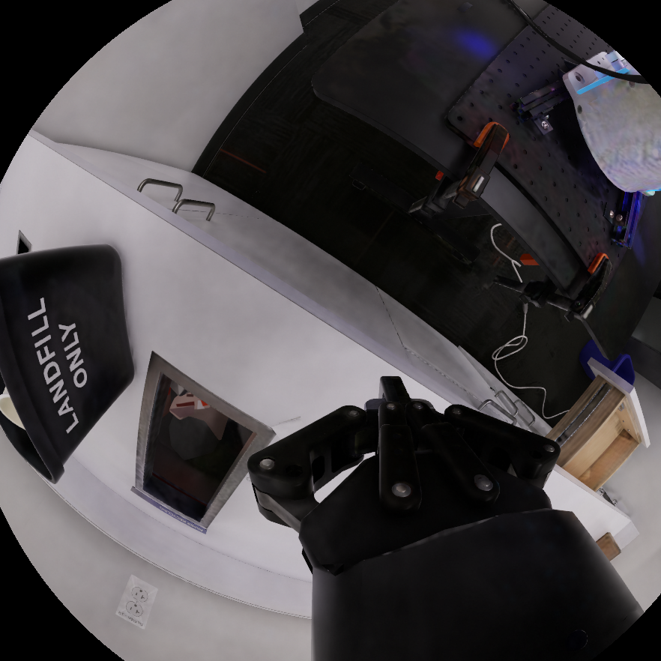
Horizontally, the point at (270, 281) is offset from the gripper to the left.
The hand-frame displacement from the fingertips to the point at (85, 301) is ten inches left, three inches up and zero inches forward.
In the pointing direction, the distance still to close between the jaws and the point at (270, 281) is three inches.
